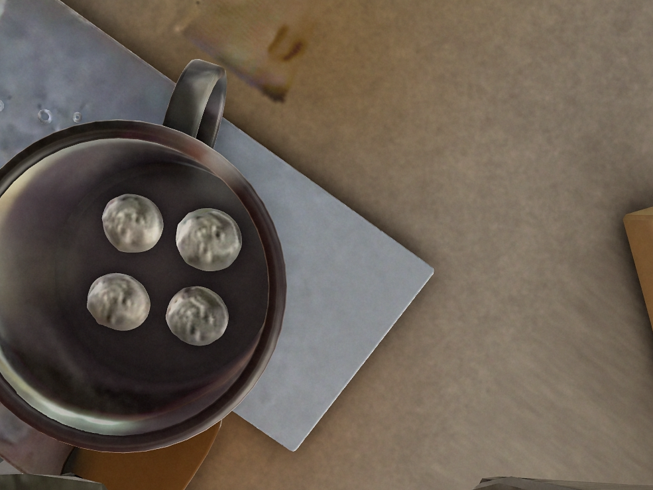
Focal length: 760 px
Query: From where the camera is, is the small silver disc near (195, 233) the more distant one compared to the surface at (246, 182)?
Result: yes
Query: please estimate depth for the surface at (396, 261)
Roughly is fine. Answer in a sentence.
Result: The depth is 0.25 meters.
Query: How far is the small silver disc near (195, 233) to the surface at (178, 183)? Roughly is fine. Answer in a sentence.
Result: That's roughly 0.02 meters.
